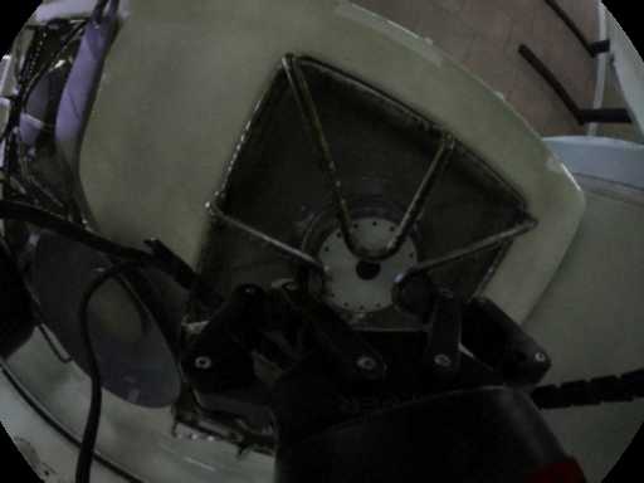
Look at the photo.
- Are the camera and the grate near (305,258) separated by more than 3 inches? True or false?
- true
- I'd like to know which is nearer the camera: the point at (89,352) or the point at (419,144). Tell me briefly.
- The point at (89,352).
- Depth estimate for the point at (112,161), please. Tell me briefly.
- The point at (112,161) sits about 6.0 inches away.
